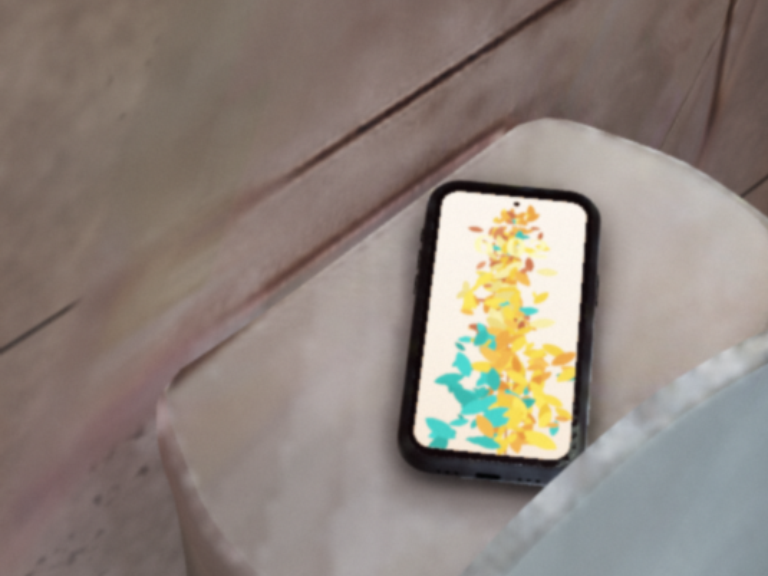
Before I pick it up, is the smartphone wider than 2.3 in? yes
